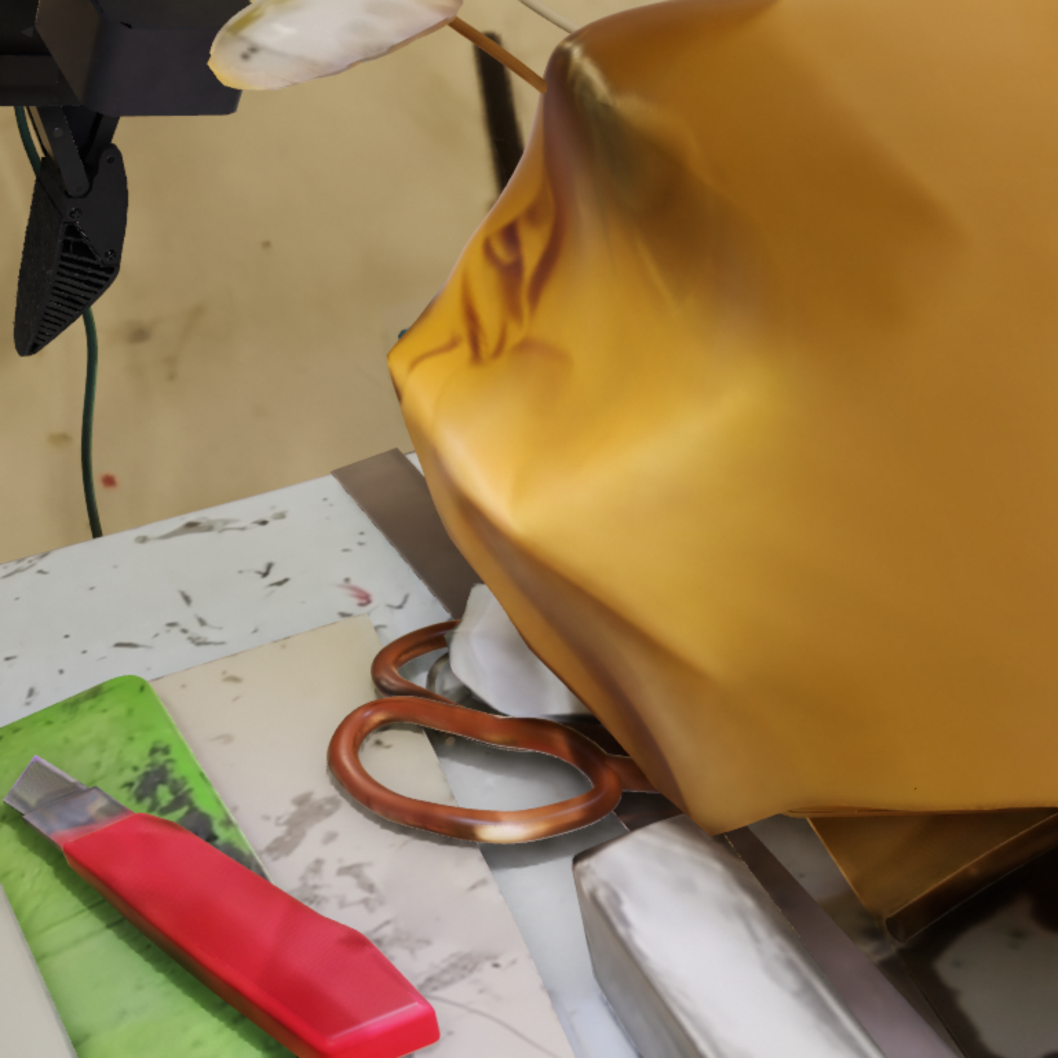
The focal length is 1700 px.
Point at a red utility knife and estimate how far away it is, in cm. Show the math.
Pixel: (296, 998)
Endpoints: (183, 968), (255, 873)
Span in pixels = √((255 − 183)² + (968 − 873)²) = 119 px
Real span ≈ 3.0 cm
Depth = focal length × real span / span in pixels = 1700 × 3.0 / 119 = 42.9 cm
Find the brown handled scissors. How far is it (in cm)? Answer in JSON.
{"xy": [561, 740], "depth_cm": 51.3}
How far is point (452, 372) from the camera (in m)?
0.430
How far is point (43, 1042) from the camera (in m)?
0.429
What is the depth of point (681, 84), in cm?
35.3
